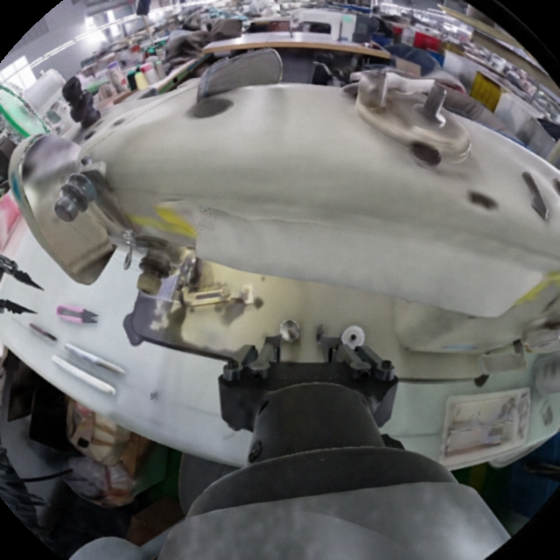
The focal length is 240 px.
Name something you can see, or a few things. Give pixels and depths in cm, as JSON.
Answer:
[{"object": "pink handled thread snips", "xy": [81, 321], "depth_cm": 27.2}, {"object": "parts tray", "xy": [471, 440], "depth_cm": 20.1}, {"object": "white rod", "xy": [86, 376], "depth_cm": 23.4}]

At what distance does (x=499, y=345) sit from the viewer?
0.639 feet

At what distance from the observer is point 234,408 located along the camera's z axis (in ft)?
0.34

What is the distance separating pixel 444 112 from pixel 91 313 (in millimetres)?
420

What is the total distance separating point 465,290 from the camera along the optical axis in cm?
10.2

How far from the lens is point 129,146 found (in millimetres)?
82

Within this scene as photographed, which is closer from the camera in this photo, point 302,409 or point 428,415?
point 302,409

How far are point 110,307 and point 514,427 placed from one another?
23.98 inches

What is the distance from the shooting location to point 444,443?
0.20 meters

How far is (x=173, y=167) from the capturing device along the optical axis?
0.08 meters

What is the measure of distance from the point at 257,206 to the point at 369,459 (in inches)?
3.21

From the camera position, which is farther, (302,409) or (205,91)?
(205,91)

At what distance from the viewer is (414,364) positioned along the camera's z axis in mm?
244

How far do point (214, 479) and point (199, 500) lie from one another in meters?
0.78

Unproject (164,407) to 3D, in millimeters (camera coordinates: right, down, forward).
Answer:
(-134, 147, 233)

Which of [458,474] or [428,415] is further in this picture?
[458,474]

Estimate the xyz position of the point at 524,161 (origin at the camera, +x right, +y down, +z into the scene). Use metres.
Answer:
(0.144, -0.070, 0.079)

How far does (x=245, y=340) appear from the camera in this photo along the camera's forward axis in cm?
26.5
